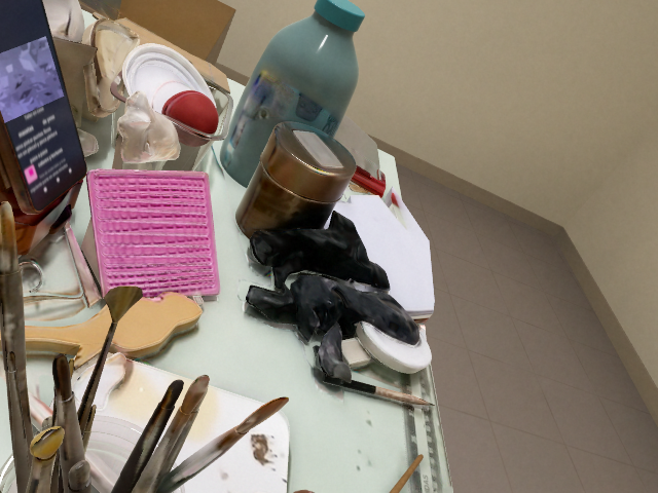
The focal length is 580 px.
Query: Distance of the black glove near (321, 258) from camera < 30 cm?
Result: no
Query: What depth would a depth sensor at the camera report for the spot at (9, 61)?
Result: 34.6 cm
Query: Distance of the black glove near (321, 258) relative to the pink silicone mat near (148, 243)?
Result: 17.4 cm
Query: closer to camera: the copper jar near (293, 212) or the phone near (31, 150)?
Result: the phone
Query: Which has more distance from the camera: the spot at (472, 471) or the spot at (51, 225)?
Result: the spot at (472, 471)
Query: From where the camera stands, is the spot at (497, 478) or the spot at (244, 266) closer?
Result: the spot at (244, 266)
